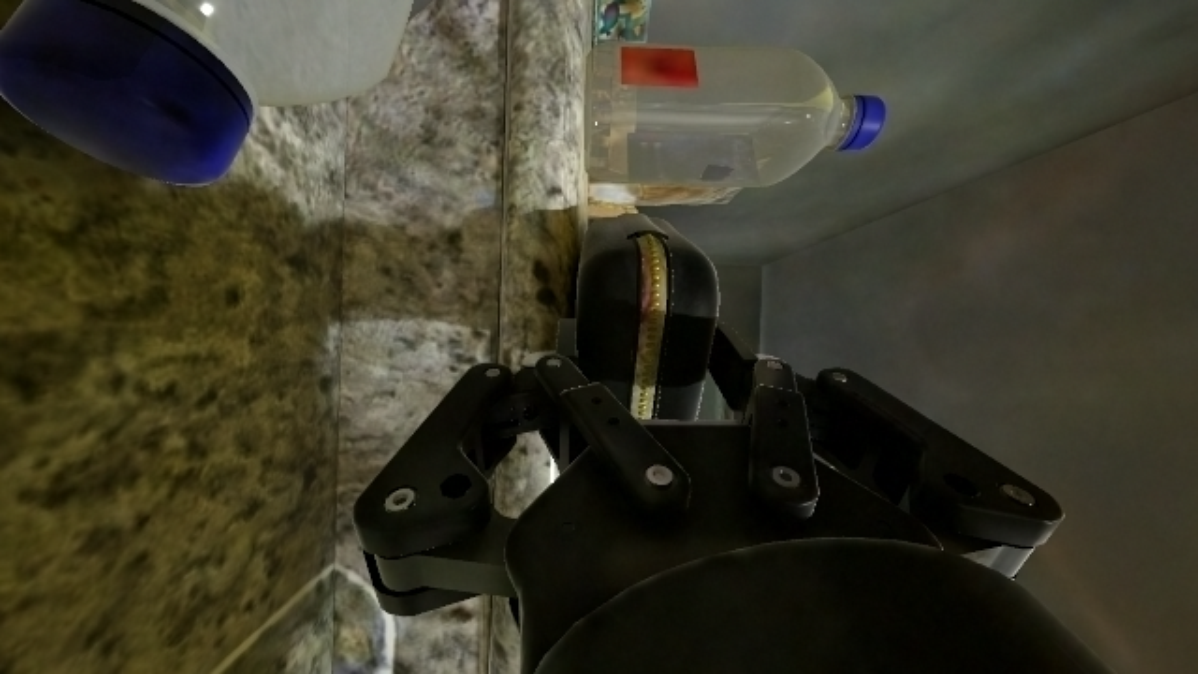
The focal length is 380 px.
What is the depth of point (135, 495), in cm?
10.3
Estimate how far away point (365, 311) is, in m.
0.185
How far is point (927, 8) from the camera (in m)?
0.896
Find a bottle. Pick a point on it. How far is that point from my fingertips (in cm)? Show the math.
Where the fingertips would meet: at (640, 336), depth ≈ 17.2 cm
Bottle: at (785, 117), depth ≈ 20.3 cm
Forward = object depth − fingertip depth = 20.3 − 17.2 = 3.1 cm
Right of the fingertips ≈ 8.2 cm
Down from the fingertips ≈ -11.9 cm
Distance = √(forward² + right² + down²) = √(3.1² + 8.2² + (-11.9)²) = 14.8 cm
